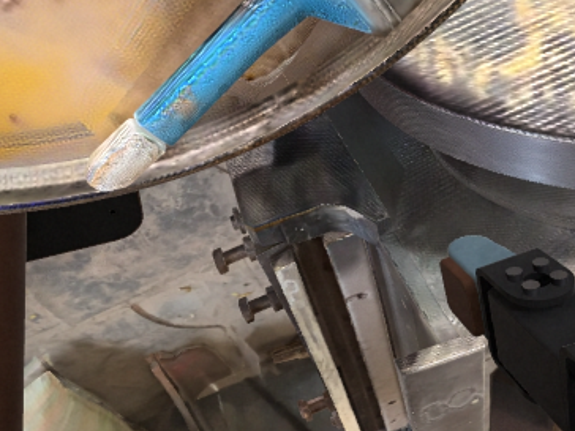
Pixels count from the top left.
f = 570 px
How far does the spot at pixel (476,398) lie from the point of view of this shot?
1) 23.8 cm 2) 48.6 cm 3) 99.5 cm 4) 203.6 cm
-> 2
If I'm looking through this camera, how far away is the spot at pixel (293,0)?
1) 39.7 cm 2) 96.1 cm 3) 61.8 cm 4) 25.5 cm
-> 4
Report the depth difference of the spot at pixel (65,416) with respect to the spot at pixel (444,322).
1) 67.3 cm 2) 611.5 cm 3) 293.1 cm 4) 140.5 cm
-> 4
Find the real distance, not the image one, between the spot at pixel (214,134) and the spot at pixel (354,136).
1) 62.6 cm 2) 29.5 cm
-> 2
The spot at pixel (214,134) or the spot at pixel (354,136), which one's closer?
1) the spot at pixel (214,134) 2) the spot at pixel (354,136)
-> 1
